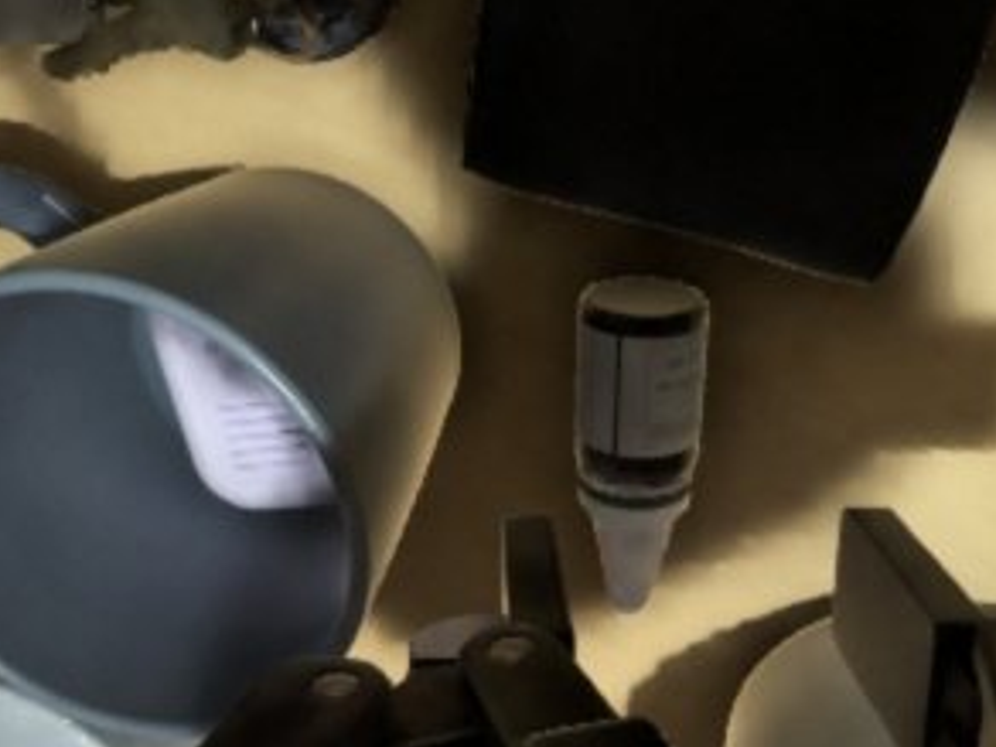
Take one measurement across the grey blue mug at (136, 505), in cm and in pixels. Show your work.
True size ≈ 9.4 cm
Edges: (128, 733), (148, 204)
Size in the image = √((148 - 128)² + (733 - 204)²) = 529 px
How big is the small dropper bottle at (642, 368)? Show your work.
True size ≈ 4.4 cm
Edges: (642, 277), (642, 487)
Size in the image = 487 - 277 = 210 px
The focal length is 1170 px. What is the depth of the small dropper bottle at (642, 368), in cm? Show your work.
Distance = focal length · true size / size in the image = 1170 · 4.4 / 210 = 24.5 cm
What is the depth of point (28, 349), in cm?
22.6
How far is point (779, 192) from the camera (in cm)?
20.8
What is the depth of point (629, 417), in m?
0.233
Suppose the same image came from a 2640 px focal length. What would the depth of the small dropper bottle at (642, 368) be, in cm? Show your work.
Distance = focal length · true size / size in the image = 2640 · 4.4 / 210 = 55.3 cm
